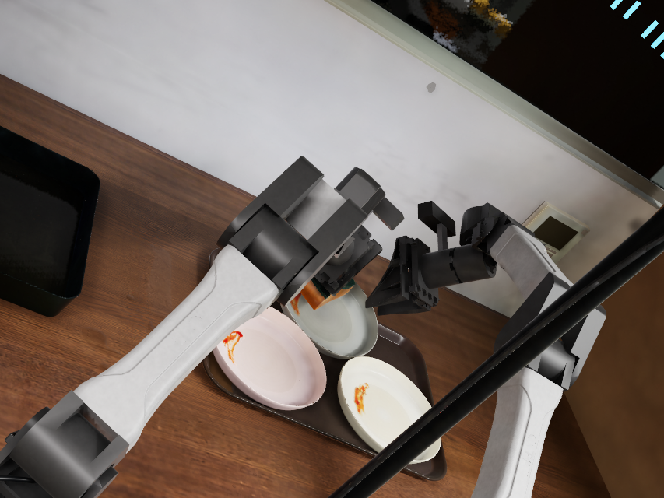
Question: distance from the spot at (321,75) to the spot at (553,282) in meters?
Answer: 0.54m.

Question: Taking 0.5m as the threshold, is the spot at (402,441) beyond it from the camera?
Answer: Yes.

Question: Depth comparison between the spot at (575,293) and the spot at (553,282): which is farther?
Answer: The spot at (553,282).

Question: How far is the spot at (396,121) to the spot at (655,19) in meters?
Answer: 0.46m.

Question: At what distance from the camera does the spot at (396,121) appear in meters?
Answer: 1.46m.

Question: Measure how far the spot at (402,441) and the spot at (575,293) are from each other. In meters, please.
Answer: 0.19m.

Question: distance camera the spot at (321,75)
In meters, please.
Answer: 1.38m.

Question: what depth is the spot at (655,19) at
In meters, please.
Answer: 1.45m.

